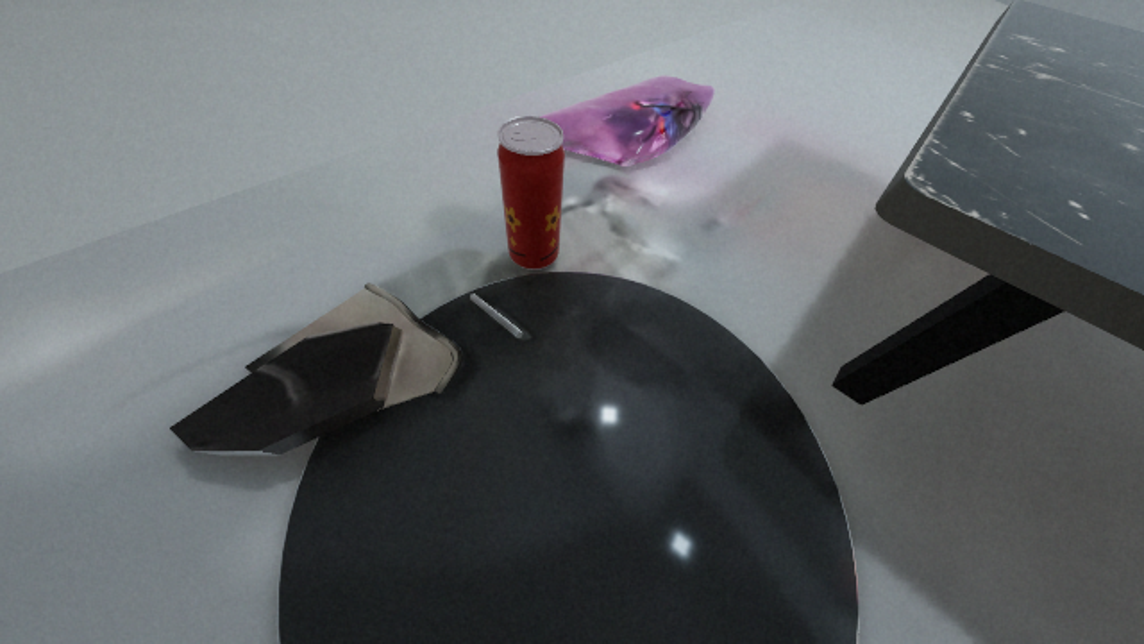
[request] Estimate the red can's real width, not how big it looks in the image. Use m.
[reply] Something like 0.054m.
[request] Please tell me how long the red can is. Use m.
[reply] Roughly 0.144m.
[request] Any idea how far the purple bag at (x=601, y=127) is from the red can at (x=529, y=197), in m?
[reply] Roughly 0.266m.
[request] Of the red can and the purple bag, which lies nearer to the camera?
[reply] Going with the red can.
